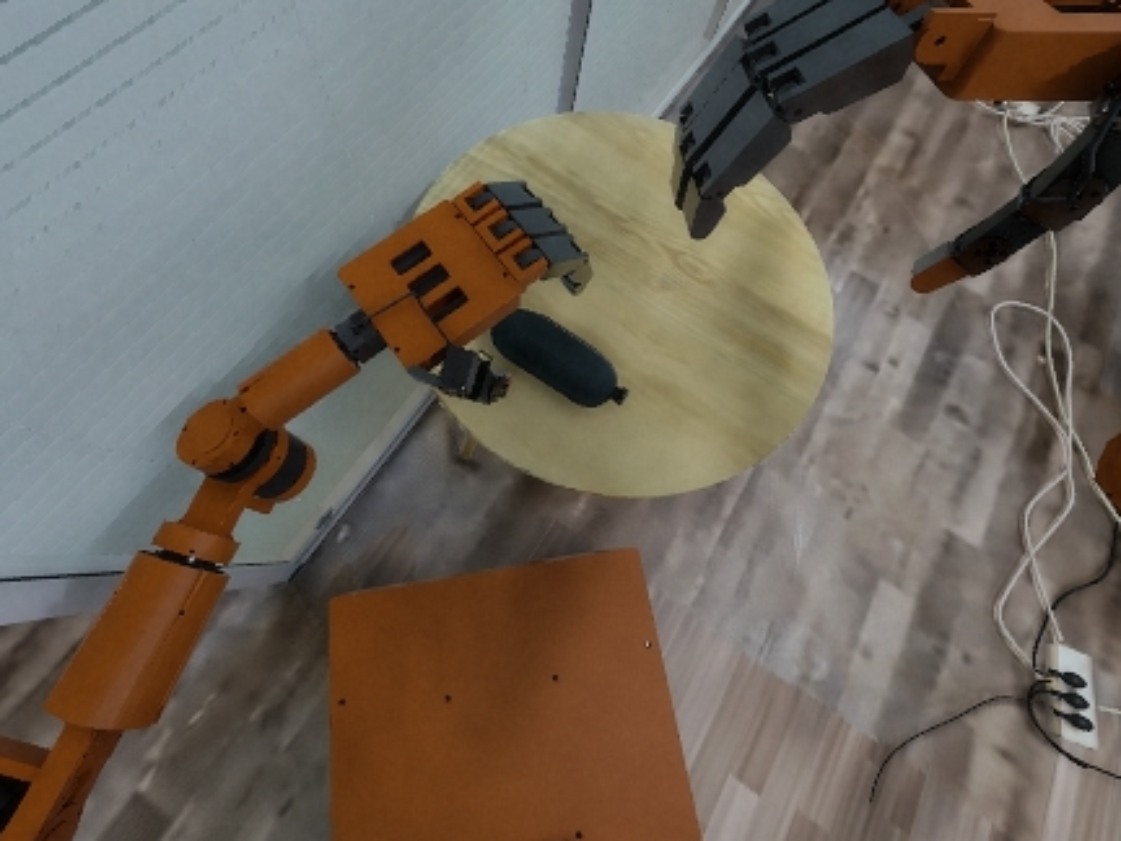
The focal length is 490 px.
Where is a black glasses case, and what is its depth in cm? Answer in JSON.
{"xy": [546, 346], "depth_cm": 56.6}
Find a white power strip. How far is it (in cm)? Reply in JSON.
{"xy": [1060, 681], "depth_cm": 114.1}
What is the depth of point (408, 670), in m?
0.839
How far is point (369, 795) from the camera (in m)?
0.776
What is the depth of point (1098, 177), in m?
0.264
